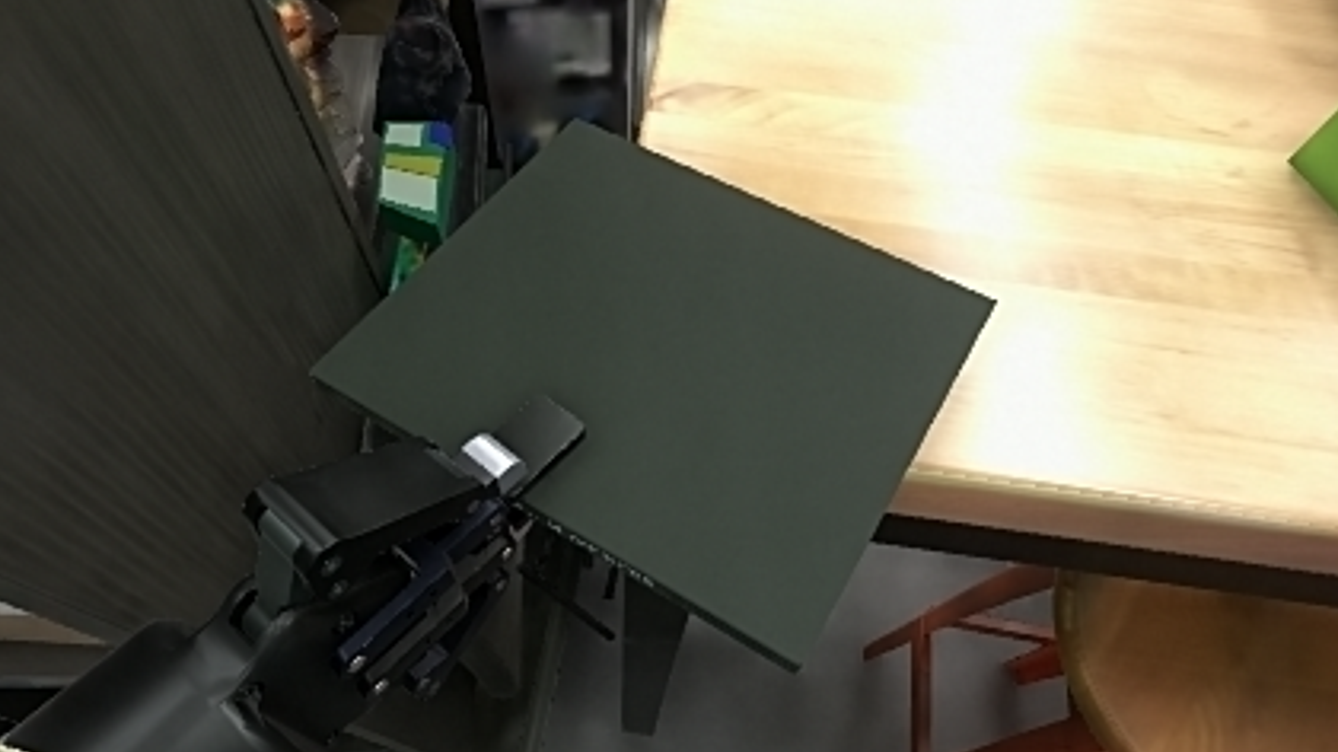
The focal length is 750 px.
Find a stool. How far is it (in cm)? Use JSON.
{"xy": [1336, 734], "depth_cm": 55.3}
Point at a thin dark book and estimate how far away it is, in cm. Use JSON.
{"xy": [785, 450], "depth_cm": 25.7}
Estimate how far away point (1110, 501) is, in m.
0.282
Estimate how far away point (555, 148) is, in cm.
32.9
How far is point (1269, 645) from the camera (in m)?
0.580
